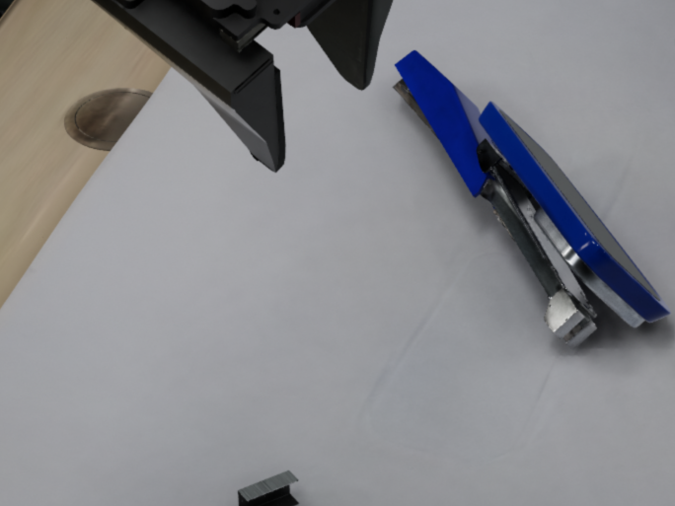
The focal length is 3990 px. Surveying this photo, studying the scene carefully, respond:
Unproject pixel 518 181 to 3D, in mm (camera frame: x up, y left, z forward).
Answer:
(32, -80, 1768)

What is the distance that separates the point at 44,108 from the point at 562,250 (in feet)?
1.073

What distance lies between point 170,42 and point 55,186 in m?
0.431

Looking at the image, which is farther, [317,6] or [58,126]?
[58,126]

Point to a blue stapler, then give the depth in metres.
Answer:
(553, 243), 1.669 metres

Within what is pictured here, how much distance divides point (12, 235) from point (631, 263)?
0.951 ft

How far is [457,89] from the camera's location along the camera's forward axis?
179.8 cm

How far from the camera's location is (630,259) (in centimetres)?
171.1

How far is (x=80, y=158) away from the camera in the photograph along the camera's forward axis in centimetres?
184.7

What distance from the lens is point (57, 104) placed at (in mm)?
1885

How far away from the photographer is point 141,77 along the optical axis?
1.902 meters

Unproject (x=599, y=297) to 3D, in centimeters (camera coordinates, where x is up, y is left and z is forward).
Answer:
(-1.9, -10.9, 166.2)

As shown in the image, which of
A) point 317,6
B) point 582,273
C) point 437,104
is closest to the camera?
point 317,6

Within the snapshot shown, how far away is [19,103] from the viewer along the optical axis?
6.189ft

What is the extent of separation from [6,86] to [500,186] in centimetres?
28.3

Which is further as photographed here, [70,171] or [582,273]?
[70,171]

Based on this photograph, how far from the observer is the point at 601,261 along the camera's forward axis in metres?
1.650

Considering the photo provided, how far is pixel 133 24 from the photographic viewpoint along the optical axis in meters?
1.415
